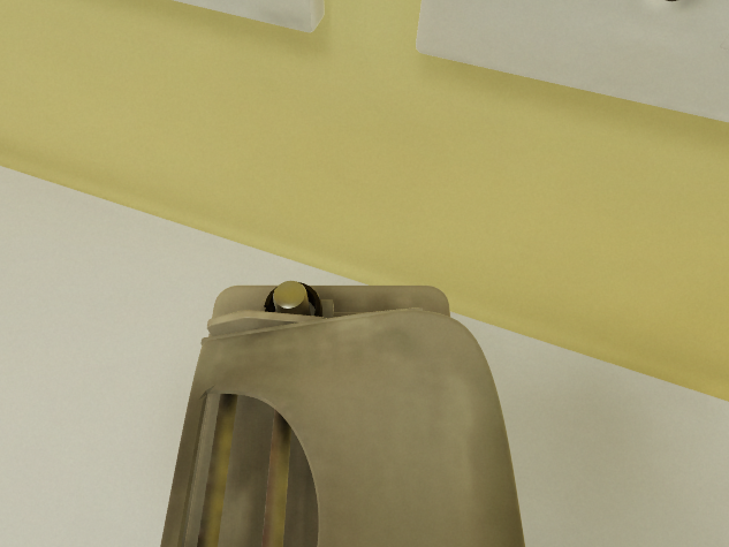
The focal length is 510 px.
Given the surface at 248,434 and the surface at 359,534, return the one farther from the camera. surface at 248,434
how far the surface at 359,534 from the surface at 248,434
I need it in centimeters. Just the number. 3.9
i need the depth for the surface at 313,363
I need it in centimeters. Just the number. 8.4
